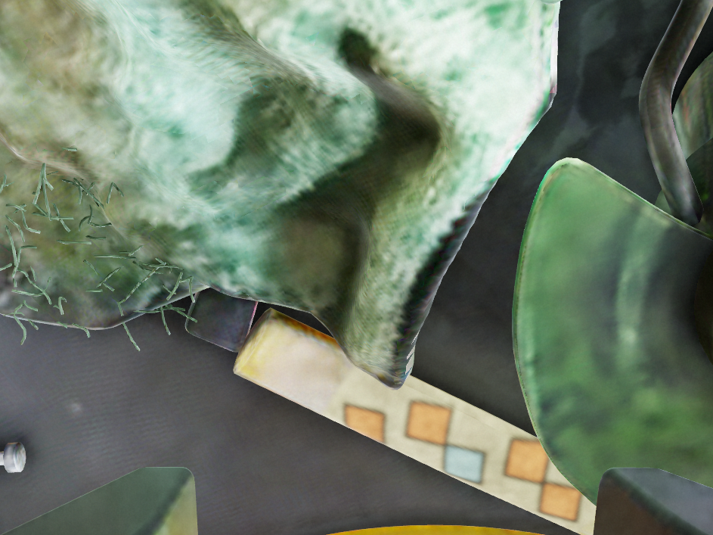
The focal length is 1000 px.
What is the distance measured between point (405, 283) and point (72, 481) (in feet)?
0.39

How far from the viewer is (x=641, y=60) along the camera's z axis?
7.71 inches

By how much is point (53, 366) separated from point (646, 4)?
147 millimetres

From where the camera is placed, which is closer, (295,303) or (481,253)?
(295,303)

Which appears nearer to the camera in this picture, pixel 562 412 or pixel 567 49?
pixel 562 412

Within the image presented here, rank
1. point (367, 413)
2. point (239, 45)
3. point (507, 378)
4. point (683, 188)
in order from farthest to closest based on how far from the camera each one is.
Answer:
point (507, 378), point (367, 413), point (683, 188), point (239, 45)

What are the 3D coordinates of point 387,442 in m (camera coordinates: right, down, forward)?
(0.007, 0.037, 0.213)

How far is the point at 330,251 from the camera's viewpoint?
181 mm

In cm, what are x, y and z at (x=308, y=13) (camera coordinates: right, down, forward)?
(-0.6, -3.3, 12.9)

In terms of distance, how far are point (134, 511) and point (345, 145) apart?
0.10m

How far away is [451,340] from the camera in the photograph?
22.4 cm

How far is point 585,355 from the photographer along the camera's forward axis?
0.527 ft

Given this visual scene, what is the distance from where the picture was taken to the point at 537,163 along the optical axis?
0.20 meters

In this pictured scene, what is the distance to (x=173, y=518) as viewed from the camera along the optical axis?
6.4 cm

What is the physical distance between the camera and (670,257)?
15.5cm

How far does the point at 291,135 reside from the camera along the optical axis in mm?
162

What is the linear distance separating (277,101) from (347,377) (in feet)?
0.22
